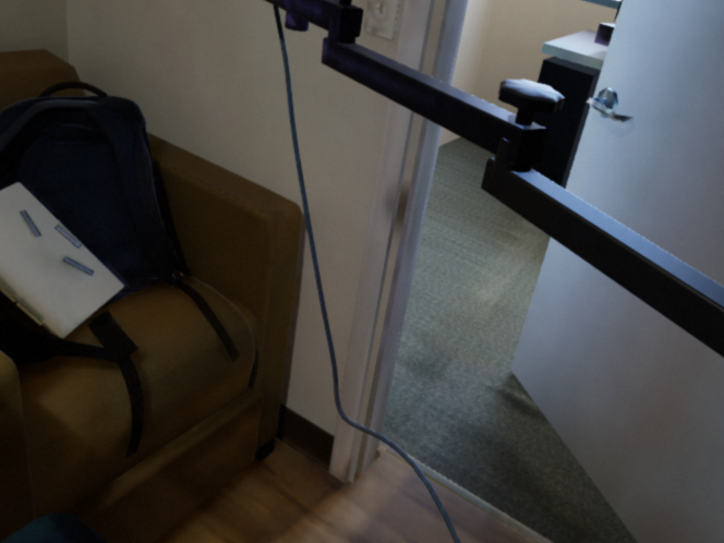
(1) Find the depth of the surface at (297, 292). [m] Number only.
Solution: 1.64
(2) Tell me: the surface at (450, 478) or the surface at (218, 3), which is nearer the camera?
Solution: surface at (218, 3)
(3) Need depth of the surface at (141, 167) from the camera. [m] Number only.
Solution: 1.46
(4) How far is the surface at (202, 258) from me, looking through this camera? [m] Number only.
Solution: 1.59
